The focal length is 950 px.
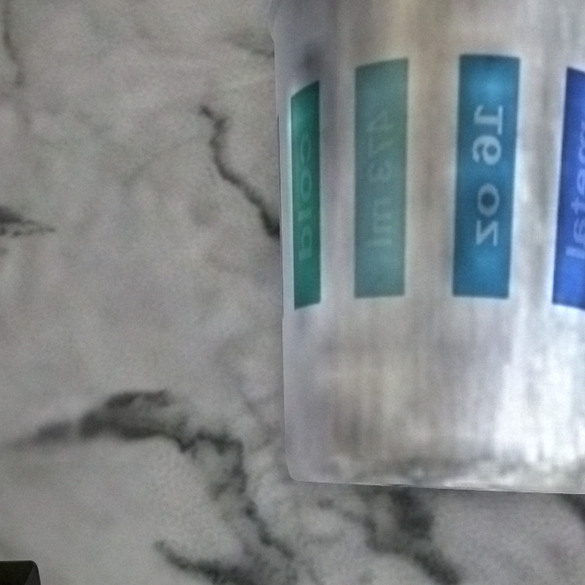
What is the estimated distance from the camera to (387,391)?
0.173 metres

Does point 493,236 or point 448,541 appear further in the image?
point 448,541

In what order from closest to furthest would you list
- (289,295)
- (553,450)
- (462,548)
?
(553,450), (289,295), (462,548)

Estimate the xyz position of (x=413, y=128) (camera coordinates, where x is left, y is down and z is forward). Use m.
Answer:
(-0.023, -0.031, 0.177)

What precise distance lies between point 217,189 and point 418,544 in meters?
0.108

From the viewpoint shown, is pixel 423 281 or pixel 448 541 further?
pixel 448 541

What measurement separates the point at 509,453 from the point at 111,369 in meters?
0.117

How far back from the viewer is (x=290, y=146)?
201mm

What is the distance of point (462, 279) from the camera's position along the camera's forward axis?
6.75 inches

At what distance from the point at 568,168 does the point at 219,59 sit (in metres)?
0.129

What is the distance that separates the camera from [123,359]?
248 millimetres

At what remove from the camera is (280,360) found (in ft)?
0.804

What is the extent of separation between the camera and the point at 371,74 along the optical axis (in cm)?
18.3

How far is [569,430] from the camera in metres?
0.174

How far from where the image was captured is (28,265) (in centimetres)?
25.8

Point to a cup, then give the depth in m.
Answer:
(495,145), 0.174 m

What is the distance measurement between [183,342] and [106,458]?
3.5cm

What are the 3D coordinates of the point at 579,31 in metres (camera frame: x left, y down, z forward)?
(-0.055, -0.050, 0.180)
